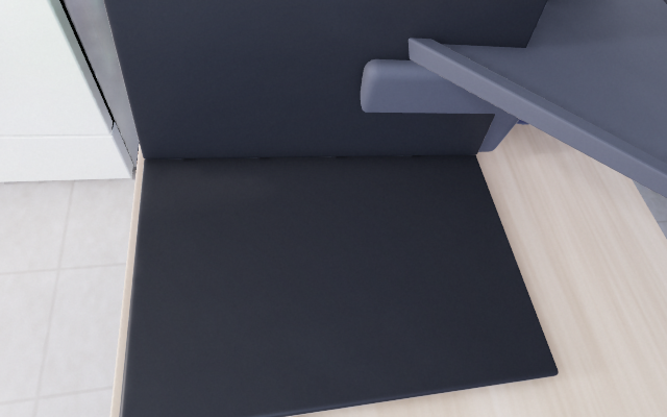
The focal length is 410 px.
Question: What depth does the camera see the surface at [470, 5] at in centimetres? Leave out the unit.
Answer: 35.4

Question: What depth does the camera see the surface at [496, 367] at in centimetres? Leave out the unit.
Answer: 36.0

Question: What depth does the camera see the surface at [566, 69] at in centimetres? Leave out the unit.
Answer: 38.7

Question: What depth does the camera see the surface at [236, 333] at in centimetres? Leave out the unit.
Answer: 33.8

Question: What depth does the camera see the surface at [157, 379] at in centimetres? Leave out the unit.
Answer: 31.1

